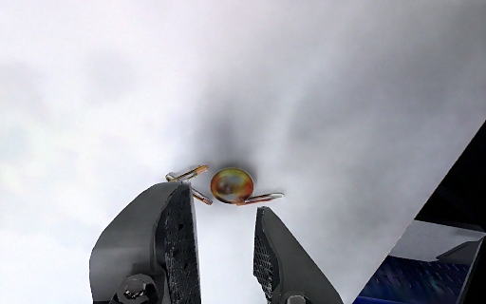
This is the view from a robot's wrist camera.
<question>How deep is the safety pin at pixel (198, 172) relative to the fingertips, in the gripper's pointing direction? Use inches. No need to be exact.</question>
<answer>1</answer>
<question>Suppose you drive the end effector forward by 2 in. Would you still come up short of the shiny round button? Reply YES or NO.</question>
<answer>NO</answer>
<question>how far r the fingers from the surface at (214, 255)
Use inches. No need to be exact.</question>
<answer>3</answer>
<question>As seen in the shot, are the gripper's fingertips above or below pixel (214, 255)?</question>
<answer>above</answer>
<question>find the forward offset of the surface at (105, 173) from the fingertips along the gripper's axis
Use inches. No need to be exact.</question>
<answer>1</answer>
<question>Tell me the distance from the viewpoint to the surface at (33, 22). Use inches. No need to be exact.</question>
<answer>6</answer>
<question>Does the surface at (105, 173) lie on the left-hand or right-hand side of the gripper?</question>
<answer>left</answer>
